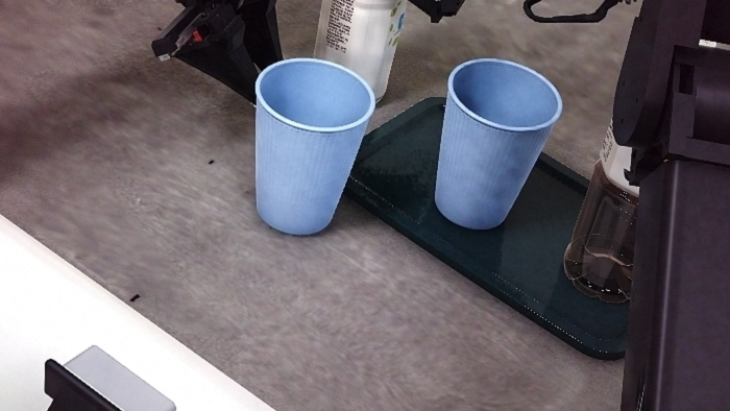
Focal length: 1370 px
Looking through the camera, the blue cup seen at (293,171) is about 93 cm away.
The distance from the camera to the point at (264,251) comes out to 96 cm.
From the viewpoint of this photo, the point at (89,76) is 108 cm away.
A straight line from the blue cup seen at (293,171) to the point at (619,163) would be 22 cm long.
